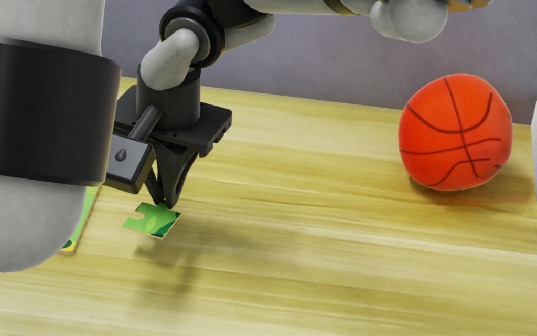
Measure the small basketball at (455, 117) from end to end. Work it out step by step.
Actual size ≈ 11.7 cm
Edge pixels: (455, 73), (455, 190)
Apparent size = 190 − 73 = 117 px
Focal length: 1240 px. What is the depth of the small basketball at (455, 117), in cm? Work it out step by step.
Depth = focal length × actual size ÷ apparent size = 1240 × 11.7 ÷ 117 = 124.0 cm
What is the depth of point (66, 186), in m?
0.583
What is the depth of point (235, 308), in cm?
110.4
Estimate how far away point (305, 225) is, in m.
1.211
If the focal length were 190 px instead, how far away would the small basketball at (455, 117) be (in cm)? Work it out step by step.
Depth = focal length × actual size ÷ apparent size = 190 × 11.7 ÷ 117 = 19.0 cm
